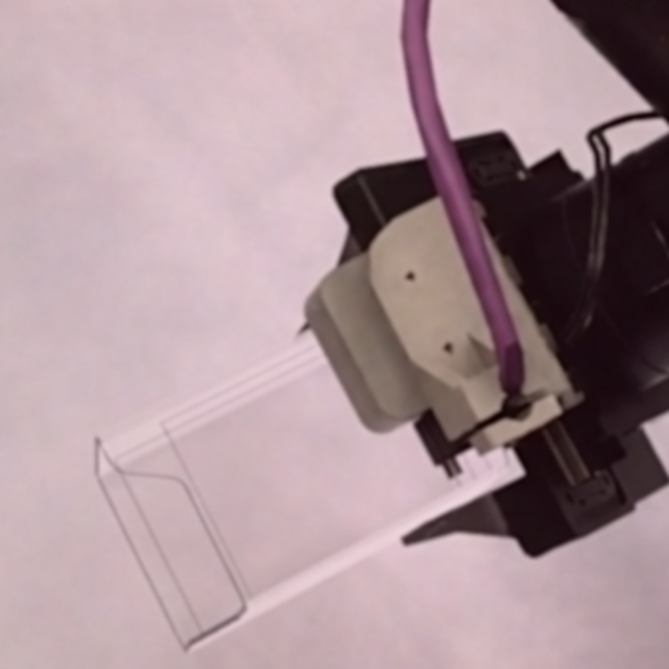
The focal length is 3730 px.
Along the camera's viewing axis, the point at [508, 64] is 1.319 m out.
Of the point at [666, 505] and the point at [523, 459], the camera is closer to the point at [523, 459].
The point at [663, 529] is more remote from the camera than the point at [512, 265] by 0.215 m.
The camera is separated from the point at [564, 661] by 1.163 m.
